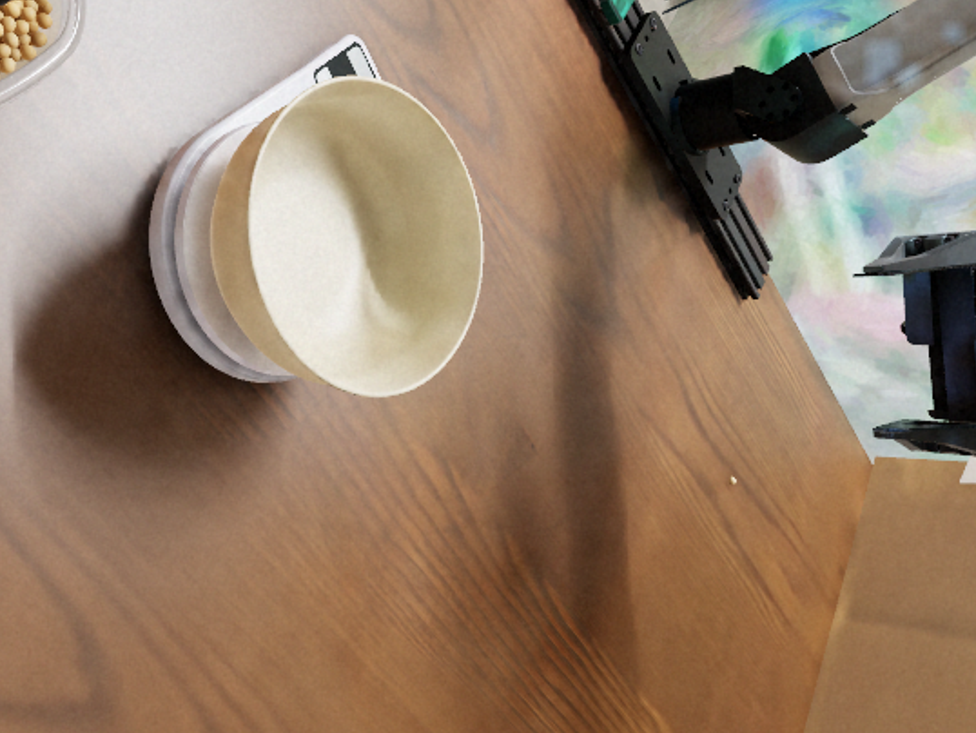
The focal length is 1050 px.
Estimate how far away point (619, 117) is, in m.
0.920
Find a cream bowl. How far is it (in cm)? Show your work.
Position in the image: (327, 291)
Endpoints: (346, 76), (346, 391)
Span in pixels = 391 - 76 = 315 px
Physical span ≈ 16.5 cm
Depth = focal length · physical span / span in pixels = 1050 · 16.5 / 315 = 55.0 cm
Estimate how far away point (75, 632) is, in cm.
51.6
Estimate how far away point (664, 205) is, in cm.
96.0
